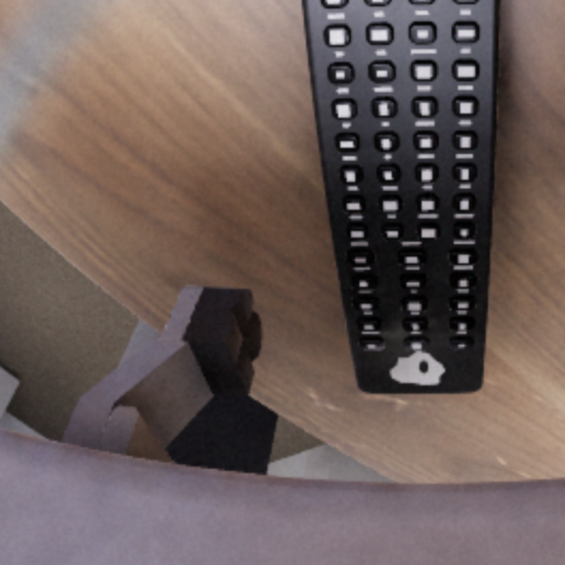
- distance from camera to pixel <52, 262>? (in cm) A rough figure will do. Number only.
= 163
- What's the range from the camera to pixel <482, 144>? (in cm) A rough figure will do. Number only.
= 13
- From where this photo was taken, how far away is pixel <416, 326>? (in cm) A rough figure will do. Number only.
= 17
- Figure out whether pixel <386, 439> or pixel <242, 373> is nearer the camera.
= pixel <242, 373>
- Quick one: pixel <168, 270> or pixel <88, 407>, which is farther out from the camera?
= pixel <168, 270>
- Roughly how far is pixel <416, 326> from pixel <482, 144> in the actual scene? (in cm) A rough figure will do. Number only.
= 7
